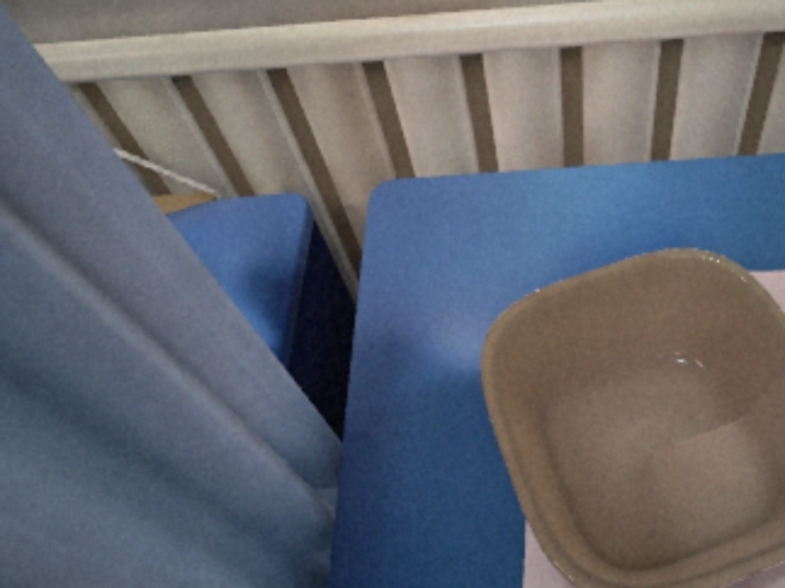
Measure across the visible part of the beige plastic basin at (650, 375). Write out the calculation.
Real size ≈ 21.3 cm
Opposite edges: (622, 260), (729, 582)
Apparent size = √((729 − 622)² + (582 − 260)²) = 339 px
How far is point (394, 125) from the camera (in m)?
0.667
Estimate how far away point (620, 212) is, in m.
0.648
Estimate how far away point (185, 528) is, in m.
0.353
